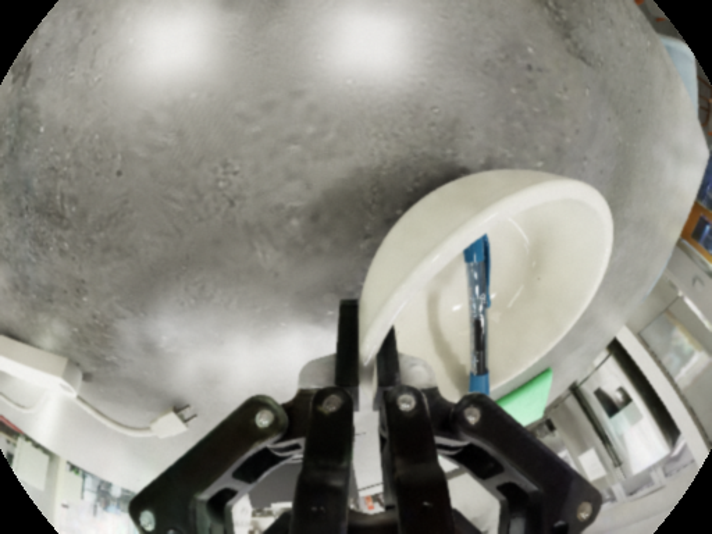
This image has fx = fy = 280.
- the spot at pixel (213, 406) to the blue pen at (477, 277) dist (millimeters): 263
- the white power strip at (64, 377) to the spot at pixel (210, 159) dist (millimeters): 248
- the spot at pixel (369, 306) to the spot at pixel (220, 142) dist (millimeters): 93
- the spot at pixel (316, 346) to the spot at pixel (192, 433) dist (millimeters): 242
- the blue pen at (477, 277) distance from viewpoint (millimeters): 121
- the white power strip at (64, 377) depth estimate (millimeters): 132
- the spot at pixel (316, 346) distance to camera (millimeters): 197
- depth reading for the spot at pixel (213, 406) (millimeters): 226
